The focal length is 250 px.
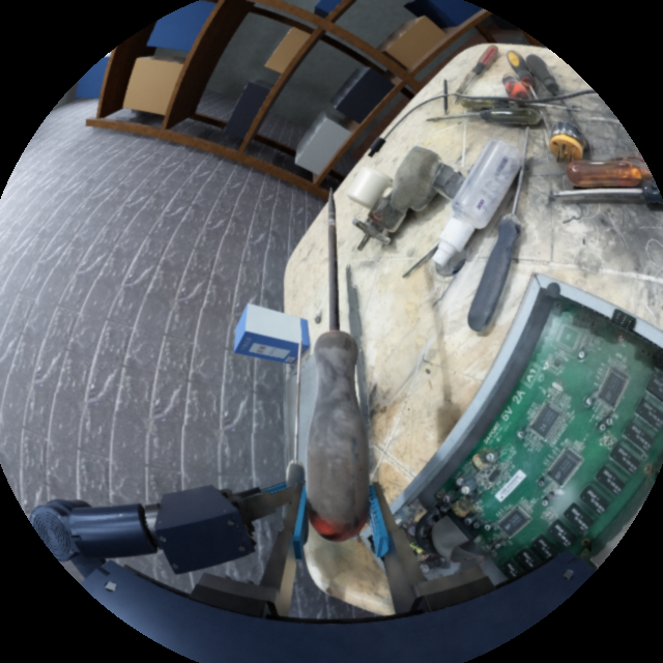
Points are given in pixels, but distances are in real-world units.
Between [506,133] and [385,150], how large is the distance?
26.7 cm

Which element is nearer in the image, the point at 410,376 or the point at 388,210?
the point at 410,376

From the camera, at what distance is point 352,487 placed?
10.9cm

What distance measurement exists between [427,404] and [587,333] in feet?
0.54

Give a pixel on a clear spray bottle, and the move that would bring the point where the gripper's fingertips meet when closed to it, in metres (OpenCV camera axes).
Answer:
(487, 190), offset (0.141, -0.232, 0.043)

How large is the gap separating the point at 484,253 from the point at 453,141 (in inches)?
7.83

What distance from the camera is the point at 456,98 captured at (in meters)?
0.23

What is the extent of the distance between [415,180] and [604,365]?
26.4 cm

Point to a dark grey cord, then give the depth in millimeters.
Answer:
(376, 147), 402 millimeters

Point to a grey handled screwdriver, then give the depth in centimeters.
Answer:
(489,292), 17.6 centimeters

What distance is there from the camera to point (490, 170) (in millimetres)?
162

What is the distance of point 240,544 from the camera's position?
0.443 feet

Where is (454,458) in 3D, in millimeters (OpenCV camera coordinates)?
(110, 114, 182)

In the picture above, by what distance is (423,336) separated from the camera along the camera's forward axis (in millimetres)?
253

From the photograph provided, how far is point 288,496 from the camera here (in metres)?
0.23

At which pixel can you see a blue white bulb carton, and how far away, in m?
(278, 329), 0.431 m

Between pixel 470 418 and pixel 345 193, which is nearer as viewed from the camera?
pixel 470 418

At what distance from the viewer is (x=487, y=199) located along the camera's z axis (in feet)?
0.57

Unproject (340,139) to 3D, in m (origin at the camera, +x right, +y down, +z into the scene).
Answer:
(0.041, -0.901, 0.908)

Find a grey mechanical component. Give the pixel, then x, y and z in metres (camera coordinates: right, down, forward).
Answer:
[399,193], at (0.083, -0.170, 0.262)

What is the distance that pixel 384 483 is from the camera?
239 millimetres

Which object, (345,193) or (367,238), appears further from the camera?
(345,193)
